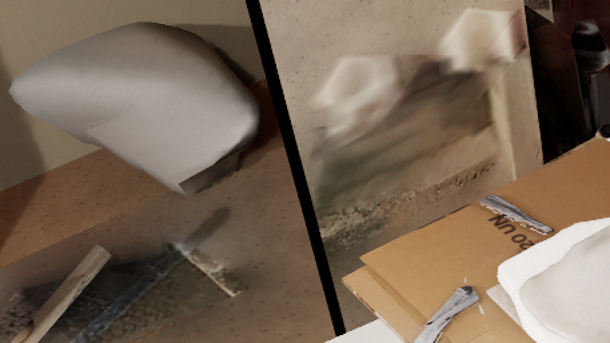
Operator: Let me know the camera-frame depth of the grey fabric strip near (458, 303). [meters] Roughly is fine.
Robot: Estimated at 2.8m.
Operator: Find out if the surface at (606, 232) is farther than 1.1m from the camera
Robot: yes
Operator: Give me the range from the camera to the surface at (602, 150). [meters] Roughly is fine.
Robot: About 3.2m from the camera.
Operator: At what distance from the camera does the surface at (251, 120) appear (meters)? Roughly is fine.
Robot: Maybe 4.4m.
